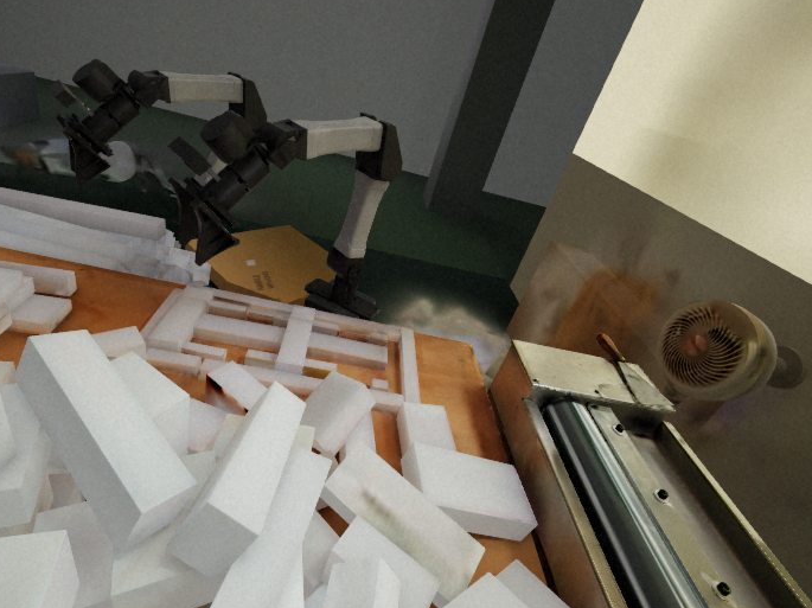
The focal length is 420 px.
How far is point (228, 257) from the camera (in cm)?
220.8
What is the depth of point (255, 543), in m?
0.342
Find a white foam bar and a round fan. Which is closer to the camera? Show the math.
White foam bar: pixel (268, 439), depth: about 40.9 cm
Round fan: pixel (695, 362), depth: about 111.2 cm
Comparison: 40.9 < 111.2
Answer: white foam bar
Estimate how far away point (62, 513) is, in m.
0.417
